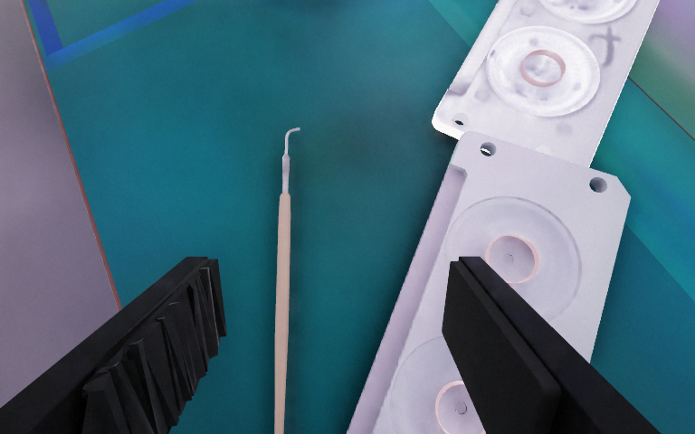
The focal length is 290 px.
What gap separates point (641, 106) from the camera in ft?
0.48

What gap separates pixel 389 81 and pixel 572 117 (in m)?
0.09

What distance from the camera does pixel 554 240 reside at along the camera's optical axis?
12.5 centimetres

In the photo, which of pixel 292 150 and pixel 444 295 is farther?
pixel 292 150

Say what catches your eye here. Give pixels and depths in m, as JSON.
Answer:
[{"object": "hooked pick", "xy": [280, 372], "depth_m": 0.124}]

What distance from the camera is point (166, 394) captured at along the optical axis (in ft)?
0.21

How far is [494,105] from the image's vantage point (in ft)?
0.48

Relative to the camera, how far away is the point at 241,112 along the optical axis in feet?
0.55

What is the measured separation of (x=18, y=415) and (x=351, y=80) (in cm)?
17.1

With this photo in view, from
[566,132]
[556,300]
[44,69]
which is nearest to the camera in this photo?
[556,300]

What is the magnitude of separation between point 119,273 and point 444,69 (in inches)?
7.95

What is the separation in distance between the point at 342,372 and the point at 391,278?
0.150ft

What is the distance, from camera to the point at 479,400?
2.76 inches

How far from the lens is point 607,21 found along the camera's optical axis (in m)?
0.15

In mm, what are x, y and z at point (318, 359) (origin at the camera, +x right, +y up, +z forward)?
(-13, -63, 130)

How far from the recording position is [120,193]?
0.16 meters

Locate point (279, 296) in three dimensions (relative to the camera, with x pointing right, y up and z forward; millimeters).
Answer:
(-31, -36, 132)

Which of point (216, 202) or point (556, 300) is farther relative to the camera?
point (216, 202)
